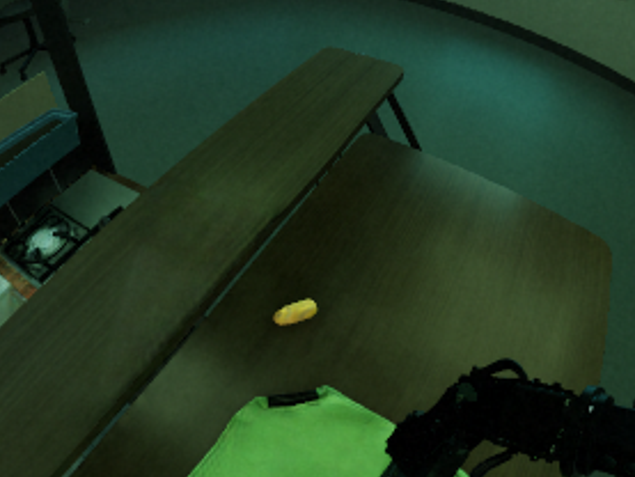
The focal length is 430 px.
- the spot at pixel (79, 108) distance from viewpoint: 70.5 centimetres
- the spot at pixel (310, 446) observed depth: 35.6 centimetres
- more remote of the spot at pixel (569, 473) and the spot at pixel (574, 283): the spot at pixel (574, 283)
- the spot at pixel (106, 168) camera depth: 80.8 centimetres
